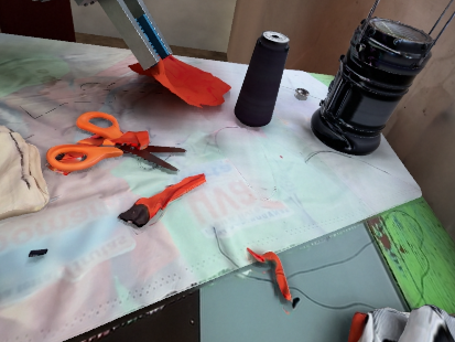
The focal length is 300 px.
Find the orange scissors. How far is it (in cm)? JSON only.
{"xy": [147, 153], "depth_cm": 31.5}
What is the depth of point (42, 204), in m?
0.25
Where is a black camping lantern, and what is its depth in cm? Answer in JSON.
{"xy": [365, 114], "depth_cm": 35.1}
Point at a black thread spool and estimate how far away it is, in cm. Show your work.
Location: (250, 99)
Edge pixels: (248, 126), (279, 33)
Apparent size = √((279 − 248)² + (126 − 33)²) = 98 px
Physical size ≈ 11.6 cm
Distance from the camera = focal length × physical size ÷ apparent size = 300 × 11.6 ÷ 98 = 35.5 cm
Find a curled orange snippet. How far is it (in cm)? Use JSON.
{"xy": [284, 290], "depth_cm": 23.0}
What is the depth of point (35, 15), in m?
0.62
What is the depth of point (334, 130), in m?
0.38
